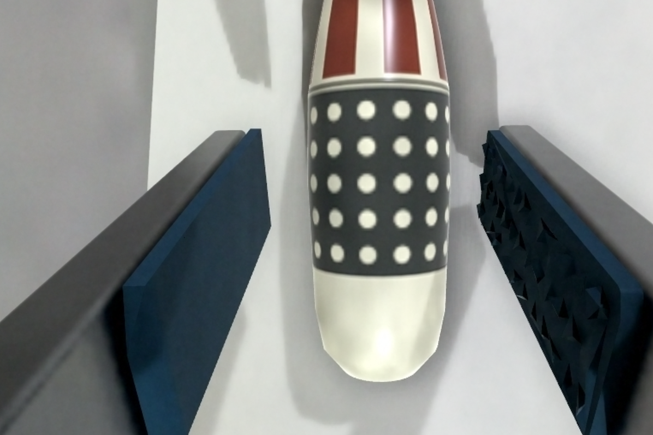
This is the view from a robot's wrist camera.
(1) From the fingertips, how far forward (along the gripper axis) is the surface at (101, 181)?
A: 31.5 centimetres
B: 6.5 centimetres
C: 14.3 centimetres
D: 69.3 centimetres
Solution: B
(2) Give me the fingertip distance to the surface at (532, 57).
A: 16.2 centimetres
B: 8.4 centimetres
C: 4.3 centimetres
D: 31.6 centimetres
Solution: C
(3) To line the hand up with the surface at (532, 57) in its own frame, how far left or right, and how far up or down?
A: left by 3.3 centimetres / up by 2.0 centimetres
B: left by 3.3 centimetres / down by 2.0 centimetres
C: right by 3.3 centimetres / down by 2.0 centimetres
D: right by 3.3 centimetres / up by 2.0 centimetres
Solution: D
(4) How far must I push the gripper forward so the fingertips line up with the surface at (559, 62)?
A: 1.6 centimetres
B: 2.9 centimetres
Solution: A
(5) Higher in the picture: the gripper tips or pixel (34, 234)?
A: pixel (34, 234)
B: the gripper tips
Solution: B
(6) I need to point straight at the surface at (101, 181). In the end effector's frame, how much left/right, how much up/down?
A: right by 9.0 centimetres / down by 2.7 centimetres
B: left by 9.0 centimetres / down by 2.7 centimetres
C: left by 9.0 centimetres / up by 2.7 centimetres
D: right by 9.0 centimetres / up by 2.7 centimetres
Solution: B
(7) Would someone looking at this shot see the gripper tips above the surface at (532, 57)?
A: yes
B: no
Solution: B
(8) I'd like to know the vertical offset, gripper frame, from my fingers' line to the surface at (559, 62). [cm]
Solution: up by 1.9 centimetres
